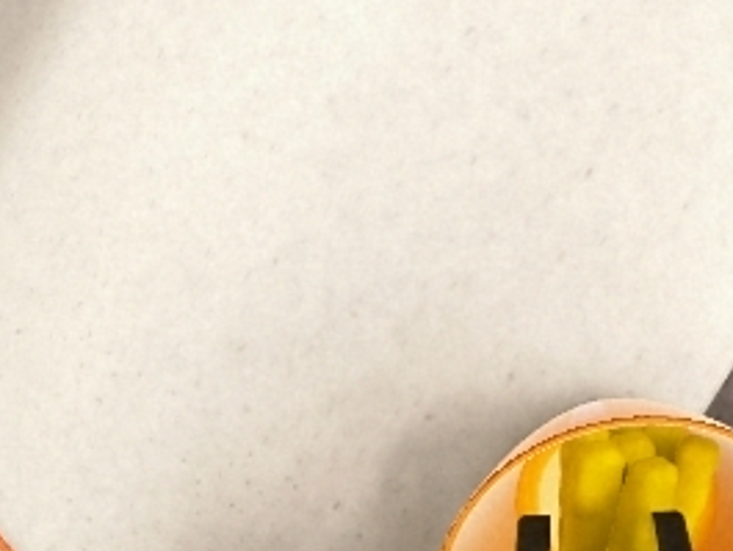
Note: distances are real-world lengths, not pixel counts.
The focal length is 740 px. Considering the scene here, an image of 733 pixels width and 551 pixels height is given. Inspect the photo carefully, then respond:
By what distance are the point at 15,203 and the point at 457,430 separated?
0.17 meters

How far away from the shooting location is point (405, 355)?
212mm

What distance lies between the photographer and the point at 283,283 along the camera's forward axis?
0.22 metres

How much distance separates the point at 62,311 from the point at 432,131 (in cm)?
14.3

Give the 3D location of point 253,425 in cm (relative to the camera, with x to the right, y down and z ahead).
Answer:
(-3.6, 4.6, 22.7)

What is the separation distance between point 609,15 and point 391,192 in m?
0.08

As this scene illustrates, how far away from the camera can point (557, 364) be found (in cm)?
20.0

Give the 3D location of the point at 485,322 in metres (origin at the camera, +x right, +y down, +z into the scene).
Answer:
(0.033, 0.013, 0.206)

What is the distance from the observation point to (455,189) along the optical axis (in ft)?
0.68

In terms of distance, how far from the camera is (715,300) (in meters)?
0.19

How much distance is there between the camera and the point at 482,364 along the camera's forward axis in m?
0.21

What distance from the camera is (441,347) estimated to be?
209 millimetres

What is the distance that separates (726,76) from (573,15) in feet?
0.16

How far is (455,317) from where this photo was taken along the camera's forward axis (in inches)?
8.18

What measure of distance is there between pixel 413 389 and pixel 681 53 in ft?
0.41

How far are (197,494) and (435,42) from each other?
16.0 cm

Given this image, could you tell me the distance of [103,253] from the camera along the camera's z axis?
0.24 meters

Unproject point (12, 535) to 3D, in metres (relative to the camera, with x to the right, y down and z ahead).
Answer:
(-0.144, 0.101, 0.260)
